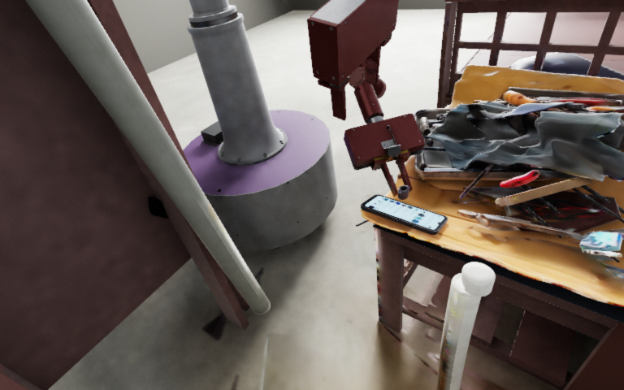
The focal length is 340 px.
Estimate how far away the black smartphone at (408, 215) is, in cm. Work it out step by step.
True size ≈ 15.8 cm
Endpoints: (365, 201), (442, 226)
Size in pixels = sqrt((442 - 365)^2 + (226 - 201)^2) = 81 px
Depth = focal length * true size / size in pixels = 340 * 15.8 / 81 = 66.3 cm
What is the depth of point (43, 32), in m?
0.517
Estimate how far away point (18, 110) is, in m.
0.516
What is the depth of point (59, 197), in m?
0.593
